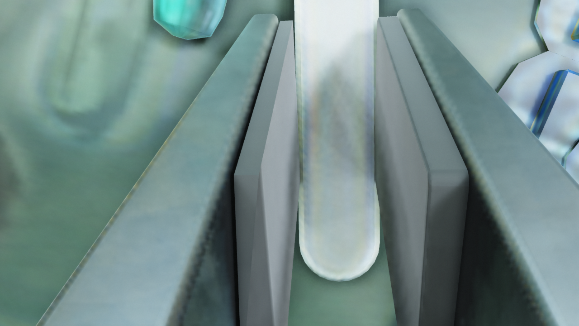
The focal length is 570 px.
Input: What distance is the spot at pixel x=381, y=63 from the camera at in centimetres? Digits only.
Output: 8.3
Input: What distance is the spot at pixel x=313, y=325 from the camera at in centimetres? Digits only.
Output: 11.3
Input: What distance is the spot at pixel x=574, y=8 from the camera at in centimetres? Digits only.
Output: 10.0
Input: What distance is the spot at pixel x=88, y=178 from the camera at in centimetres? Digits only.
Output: 11.2
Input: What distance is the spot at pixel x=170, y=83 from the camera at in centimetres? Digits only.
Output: 10.9
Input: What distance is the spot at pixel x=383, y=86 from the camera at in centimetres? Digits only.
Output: 8.0
